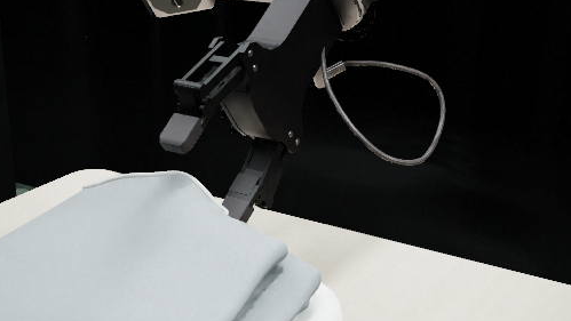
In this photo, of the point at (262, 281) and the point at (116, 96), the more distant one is the point at (116, 96).
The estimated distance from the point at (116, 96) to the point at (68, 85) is 0.16 metres.
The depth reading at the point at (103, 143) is 2.45 metres.
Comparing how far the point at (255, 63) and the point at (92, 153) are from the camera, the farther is the point at (92, 153).
